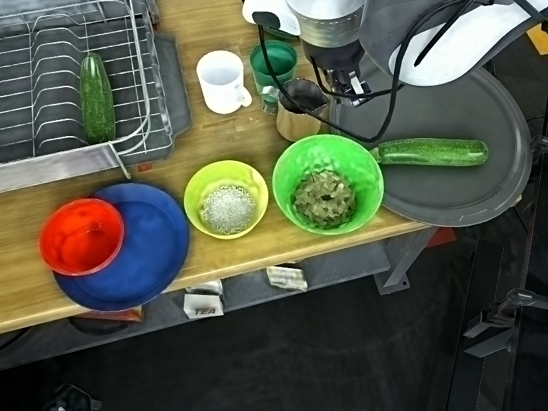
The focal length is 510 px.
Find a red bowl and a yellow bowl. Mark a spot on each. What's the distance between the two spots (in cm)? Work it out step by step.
Red bowl: pixel (63, 236), depth ≈ 70.5 cm
Yellow bowl: pixel (196, 201), depth ≈ 74.9 cm
Offset across the image ≈ 18.1 cm
Depth offset = 74.9 - 70.5 = 4.4 cm
Straight-line distance = √(offset across the image² + depth offset²) = √(18.1² + 4.4²) = 18.6 cm
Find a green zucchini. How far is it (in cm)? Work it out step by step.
Position in the image: (459, 154)
Edges: (428, 138), (428, 164)
Size in pixels = 164 - 138 = 26 px
Physical size ≈ 4.2 cm
Distance from the camera = focal length · physical size / size in pixels = 510 · 4.2 / 26 = 82.4 cm
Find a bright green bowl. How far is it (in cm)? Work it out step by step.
Position in the image: (360, 169)
Edges: (272, 184), (383, 184)
Size in pixels = 383 - 272 = 111 px
Physical size ≈ 15.9 cm
Distance from the camera = focal length · physical size / size in pixels = 510 · 15.9 / 111 = 73.1 cm
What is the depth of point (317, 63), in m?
0.553
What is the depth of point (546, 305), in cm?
67.4
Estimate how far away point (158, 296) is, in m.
1.283
